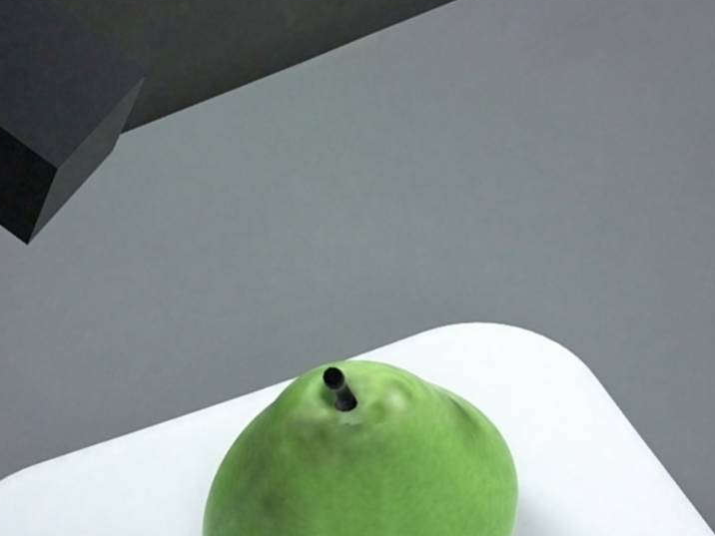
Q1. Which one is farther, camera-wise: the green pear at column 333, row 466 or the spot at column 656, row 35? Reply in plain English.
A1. I'd go with the spot at column 656, row 35.

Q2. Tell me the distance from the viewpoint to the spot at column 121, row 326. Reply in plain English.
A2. Somewhere near 68.5 cm.

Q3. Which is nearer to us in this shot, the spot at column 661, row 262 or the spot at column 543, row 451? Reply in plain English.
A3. Pretty sure it's the spot at column 543, row 451.

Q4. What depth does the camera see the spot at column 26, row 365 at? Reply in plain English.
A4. The camera is 67.2 cm from the spot at column 26, row 365.

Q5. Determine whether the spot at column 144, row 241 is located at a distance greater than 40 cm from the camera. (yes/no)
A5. Yes

